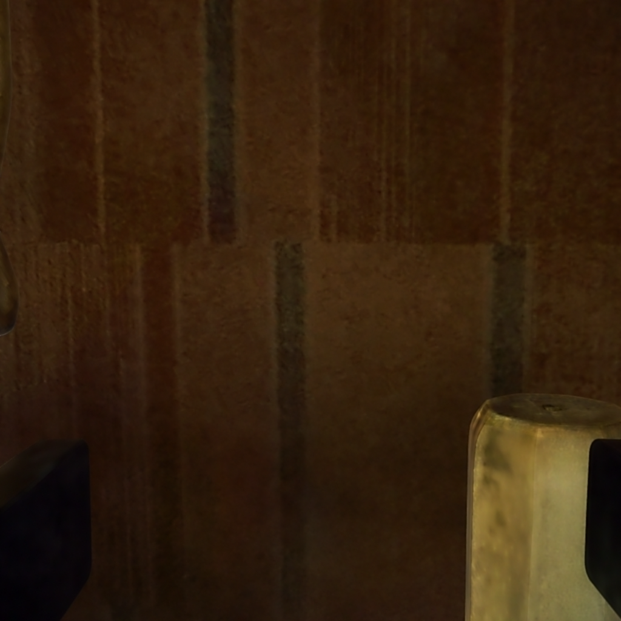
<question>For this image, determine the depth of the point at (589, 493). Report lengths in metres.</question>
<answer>0.099 metres</answer>
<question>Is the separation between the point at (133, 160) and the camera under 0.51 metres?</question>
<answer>no</answer>
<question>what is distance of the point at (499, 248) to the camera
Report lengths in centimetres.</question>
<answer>92.3 centimetres</answer>
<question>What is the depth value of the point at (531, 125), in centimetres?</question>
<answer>89.8 centimetres</answer>
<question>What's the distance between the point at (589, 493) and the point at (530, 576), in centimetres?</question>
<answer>4.2 centimetres</answer>
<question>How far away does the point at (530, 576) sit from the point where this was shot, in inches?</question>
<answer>5.2 inches</answer>
